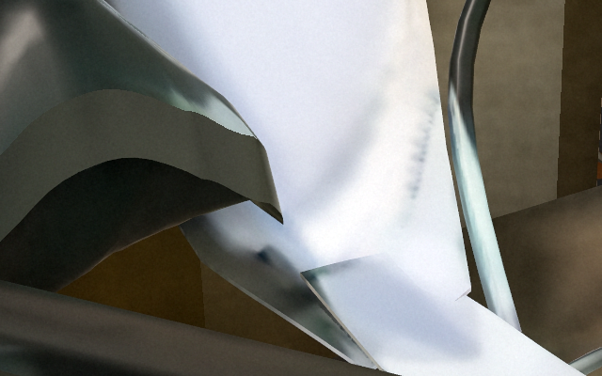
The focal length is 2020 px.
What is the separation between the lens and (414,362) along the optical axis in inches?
20.58

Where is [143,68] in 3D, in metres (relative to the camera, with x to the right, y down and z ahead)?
(-0.040, -0.031, 0.518)

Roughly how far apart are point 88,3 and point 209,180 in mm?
56

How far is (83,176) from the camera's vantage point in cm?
52.4

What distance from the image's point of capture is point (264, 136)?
56.9 centimetres

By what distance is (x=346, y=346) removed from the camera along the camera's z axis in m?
0.528

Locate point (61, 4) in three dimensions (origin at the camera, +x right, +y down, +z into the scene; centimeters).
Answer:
(-6.2, -4.7, 52.2)

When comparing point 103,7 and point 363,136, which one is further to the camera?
point 363,136

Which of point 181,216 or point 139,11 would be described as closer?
point 181,216

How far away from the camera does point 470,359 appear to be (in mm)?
524

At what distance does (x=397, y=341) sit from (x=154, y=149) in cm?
8.1

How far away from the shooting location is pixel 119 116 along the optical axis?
512 mm

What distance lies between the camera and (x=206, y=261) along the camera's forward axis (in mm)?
553

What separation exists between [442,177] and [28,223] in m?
0.118

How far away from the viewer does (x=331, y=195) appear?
0.560 m

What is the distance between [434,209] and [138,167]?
85 mm

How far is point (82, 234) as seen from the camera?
1.745 ft

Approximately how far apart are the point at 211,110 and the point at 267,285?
0.174 ft

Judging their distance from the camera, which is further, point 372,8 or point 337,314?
point 372,8

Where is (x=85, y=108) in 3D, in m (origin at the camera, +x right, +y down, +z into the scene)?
(-0.054, -0.020, 0.509)

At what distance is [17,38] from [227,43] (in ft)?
0.267
